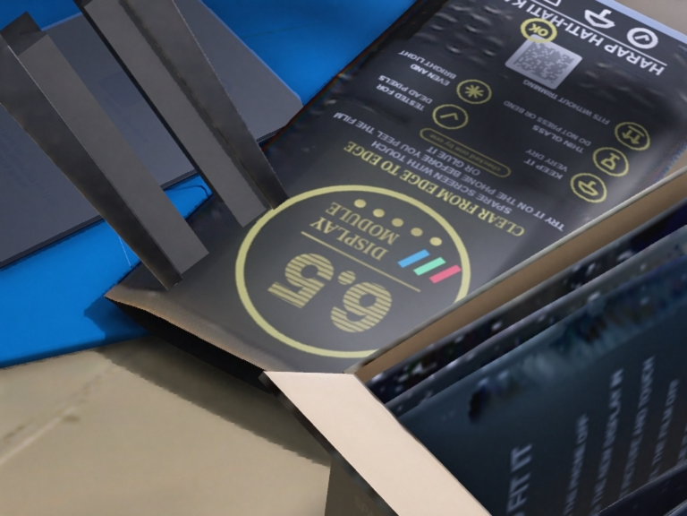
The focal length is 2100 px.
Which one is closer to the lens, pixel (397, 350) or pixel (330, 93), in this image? pixel (397, 350)
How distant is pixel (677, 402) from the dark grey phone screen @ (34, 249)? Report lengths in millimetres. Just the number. 168
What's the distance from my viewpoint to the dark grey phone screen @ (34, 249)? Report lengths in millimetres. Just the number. 516
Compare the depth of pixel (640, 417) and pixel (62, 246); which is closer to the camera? pixel (640, 417)
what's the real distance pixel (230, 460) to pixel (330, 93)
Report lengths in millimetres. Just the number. 118
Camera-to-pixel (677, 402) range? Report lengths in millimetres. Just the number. 441
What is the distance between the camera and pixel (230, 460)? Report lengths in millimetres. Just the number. 487
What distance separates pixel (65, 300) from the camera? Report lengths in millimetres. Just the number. 510
